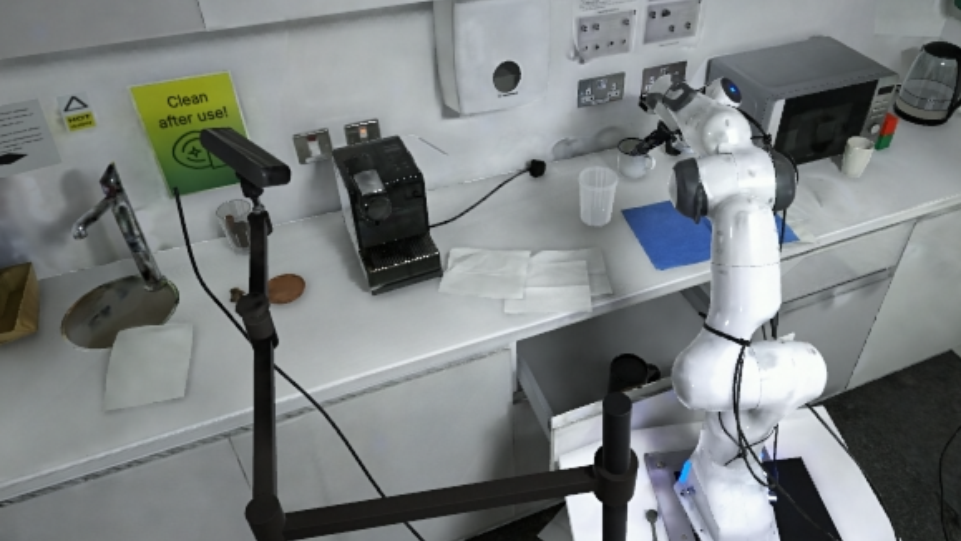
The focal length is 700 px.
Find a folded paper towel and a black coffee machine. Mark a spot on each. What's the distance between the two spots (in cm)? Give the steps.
Folded paper towel: pixel (565, 291), depth ≈ 161.3 cm
Black coffee machine: pixel (377, 203), depth ≈ 151.4 cm
Offset in the image plane ≈ 45.8 cm
Depth offset = 161.3 - 151.4 = 9.9 cm
Straight-line distance = √(offset in the image plane² + depth offset²) = √(45.8² + 9.9²) = 46.9 cm
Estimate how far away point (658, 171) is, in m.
2.023
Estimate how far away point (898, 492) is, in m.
2.191
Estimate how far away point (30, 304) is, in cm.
153.9
